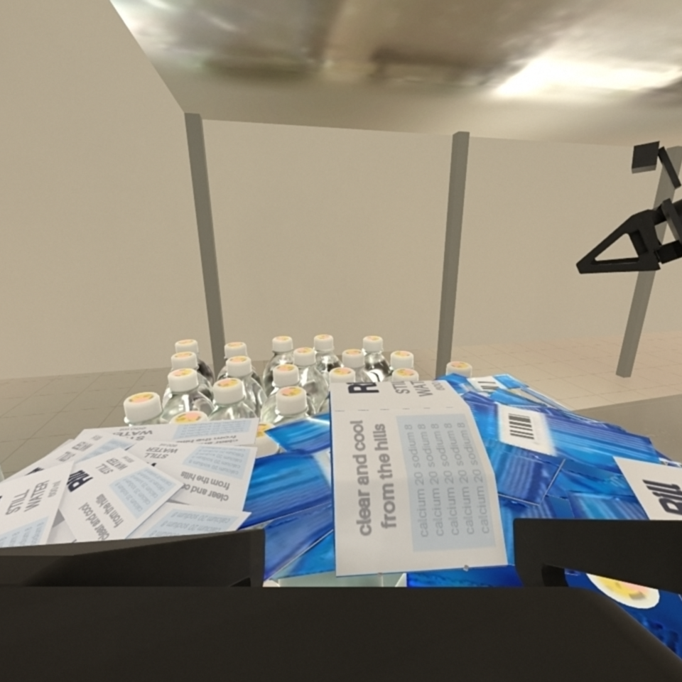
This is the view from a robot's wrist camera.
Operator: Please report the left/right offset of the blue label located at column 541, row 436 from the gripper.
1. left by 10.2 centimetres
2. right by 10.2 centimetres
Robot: 2
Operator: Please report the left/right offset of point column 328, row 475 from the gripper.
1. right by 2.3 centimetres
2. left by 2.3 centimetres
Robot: 2
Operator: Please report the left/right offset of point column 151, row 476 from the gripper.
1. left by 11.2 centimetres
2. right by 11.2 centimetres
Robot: 1
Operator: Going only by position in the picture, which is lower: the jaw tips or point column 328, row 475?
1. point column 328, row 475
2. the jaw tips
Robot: 2
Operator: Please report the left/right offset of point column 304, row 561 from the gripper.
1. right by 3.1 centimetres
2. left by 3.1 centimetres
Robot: 2
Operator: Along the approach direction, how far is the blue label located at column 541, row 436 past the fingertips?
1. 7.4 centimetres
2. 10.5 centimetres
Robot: 2
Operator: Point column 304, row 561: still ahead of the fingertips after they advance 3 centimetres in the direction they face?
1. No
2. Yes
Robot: 2
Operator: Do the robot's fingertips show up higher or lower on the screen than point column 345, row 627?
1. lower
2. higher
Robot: 2
